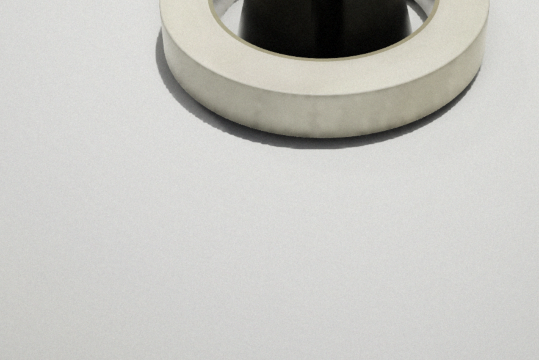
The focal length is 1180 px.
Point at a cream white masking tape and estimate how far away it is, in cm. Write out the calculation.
Position in the image: (393, 95)
Opposite edges: (161, 22), (487, 22)
Apparent size = 487 - 161 = 326 px
Real size: about 10.8 cm
Depth = focal length * real size / apparent size = 1180 * 10.8 / 326 = 39.1 cm
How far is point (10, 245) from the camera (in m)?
0.34
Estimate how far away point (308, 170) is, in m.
0.36
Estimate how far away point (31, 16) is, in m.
0.43
